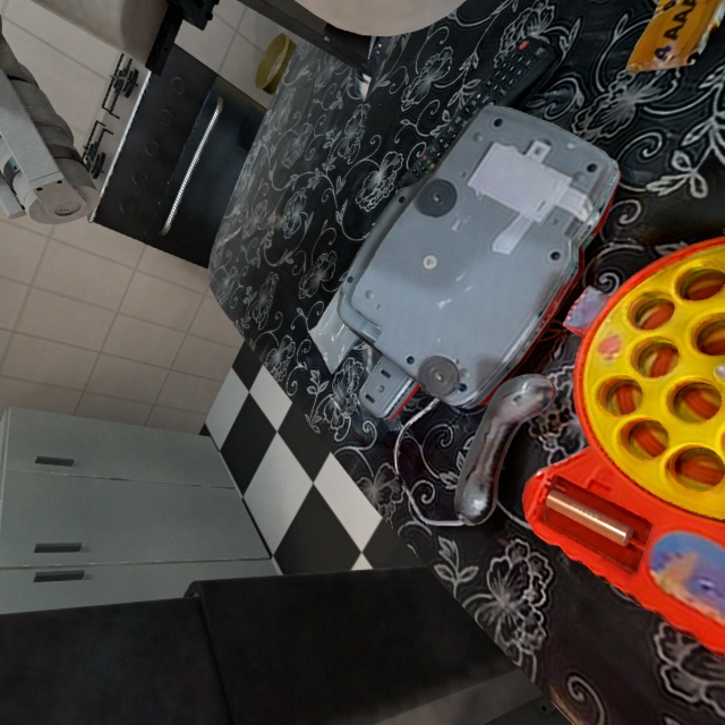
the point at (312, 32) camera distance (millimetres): 213
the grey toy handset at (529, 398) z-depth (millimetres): 279
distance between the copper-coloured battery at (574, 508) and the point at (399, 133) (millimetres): 423
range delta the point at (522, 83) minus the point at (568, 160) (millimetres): 72
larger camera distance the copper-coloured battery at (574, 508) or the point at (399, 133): point at (399, 133)
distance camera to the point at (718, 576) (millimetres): 202
